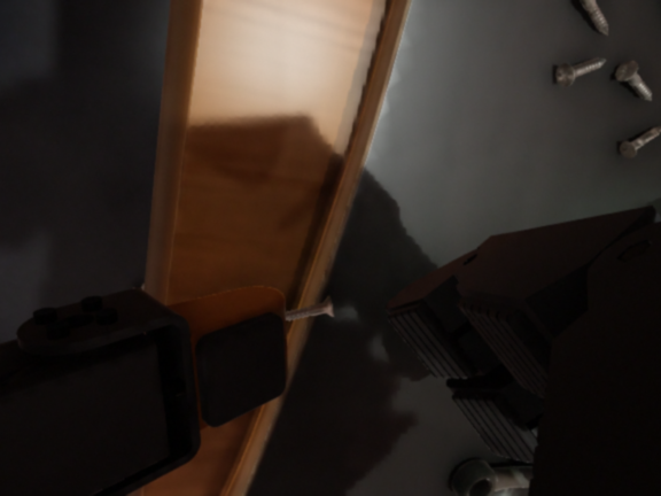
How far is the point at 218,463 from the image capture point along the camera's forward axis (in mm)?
171

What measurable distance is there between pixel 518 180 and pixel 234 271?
0.094 meters

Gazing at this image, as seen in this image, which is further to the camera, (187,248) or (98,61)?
(98,61)

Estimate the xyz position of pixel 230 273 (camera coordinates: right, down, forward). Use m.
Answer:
(-0.030, 0.008, 0.147)

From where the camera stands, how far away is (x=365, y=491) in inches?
7.11

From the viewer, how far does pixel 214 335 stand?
0.105m

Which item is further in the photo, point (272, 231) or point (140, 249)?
point (140, 249)

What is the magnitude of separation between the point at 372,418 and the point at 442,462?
43mm

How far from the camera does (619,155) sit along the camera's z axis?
0.162m

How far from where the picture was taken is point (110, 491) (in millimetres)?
100

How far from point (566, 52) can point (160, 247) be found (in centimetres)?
13.4

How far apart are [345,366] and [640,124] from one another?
0.130 metres

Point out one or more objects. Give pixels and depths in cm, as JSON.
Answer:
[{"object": "small screw", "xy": [319, 308], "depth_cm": 14.3}]

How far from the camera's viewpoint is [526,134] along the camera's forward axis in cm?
14.8

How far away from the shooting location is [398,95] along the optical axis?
131mm

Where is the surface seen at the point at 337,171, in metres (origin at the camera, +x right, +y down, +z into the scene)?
(0.002, -0.023, 0.146)

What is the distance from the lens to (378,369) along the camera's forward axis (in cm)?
16.2

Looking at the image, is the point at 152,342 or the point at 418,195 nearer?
the point at 152,342
